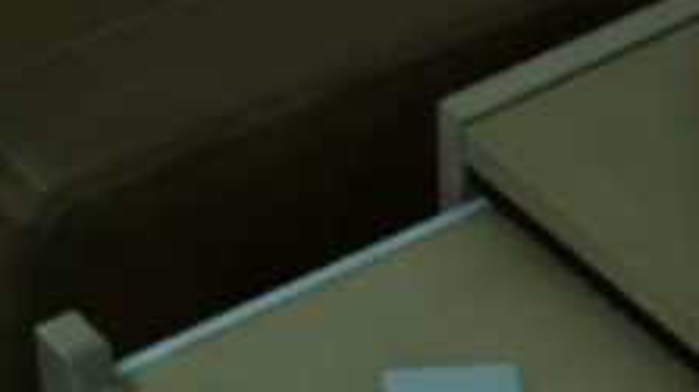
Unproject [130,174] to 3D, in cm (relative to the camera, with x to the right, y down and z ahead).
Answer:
(-9.6, -1.0, 139.0)

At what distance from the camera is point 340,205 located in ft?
4.831

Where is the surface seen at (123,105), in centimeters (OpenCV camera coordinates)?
(-10.1, -4.0, 142.1)

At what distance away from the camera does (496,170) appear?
133.6cm

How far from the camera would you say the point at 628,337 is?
1296mm

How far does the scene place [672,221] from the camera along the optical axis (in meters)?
1.293

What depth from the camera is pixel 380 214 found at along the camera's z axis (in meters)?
1.492

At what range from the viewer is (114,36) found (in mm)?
1464

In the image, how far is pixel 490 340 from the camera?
1.297 meters

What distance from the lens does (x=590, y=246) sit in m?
1.294

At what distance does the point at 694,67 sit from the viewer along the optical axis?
137.4 centimetres
